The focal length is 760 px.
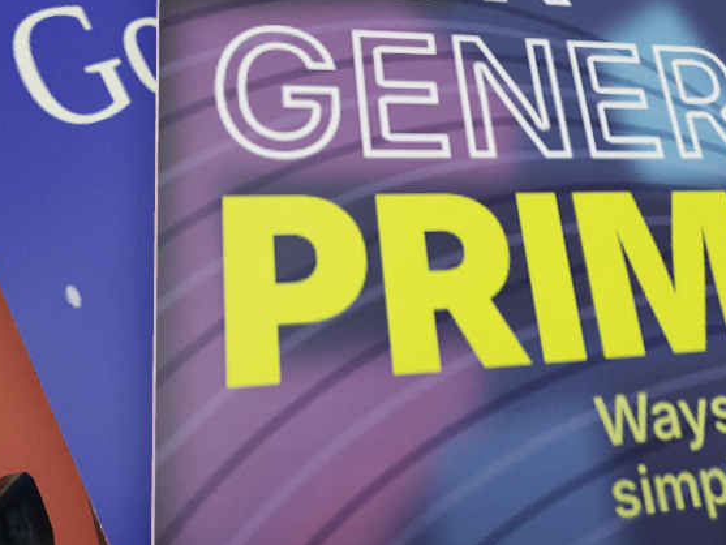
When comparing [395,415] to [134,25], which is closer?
[395,415]

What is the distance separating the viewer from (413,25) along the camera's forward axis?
12.3 centimetres

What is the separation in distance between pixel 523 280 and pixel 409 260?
1.7 cm

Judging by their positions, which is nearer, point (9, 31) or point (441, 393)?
point (441, 393)

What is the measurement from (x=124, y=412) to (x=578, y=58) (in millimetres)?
93

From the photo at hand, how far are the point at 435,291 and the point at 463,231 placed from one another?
0.035 ft

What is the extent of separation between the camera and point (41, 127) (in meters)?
0.127

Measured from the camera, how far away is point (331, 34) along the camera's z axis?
11.9cm

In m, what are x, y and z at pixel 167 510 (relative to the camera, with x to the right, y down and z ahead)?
(-0.023, 0.028, 0.090)

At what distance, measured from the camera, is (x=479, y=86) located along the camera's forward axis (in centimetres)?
12.2

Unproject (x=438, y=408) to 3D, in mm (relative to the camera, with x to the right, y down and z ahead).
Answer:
(10, 18, 101)

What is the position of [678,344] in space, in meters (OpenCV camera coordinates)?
(0.048, 0.011, 0.112)

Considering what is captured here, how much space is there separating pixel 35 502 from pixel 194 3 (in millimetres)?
74

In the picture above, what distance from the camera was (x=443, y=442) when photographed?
0.100 m

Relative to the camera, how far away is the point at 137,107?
132mm

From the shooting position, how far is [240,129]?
0.110m

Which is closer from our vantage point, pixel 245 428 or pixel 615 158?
pixel 245 428

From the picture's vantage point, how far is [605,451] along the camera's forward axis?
4.08 inches

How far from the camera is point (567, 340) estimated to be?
108 mm

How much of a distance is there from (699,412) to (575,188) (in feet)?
0.126

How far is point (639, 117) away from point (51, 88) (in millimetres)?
99
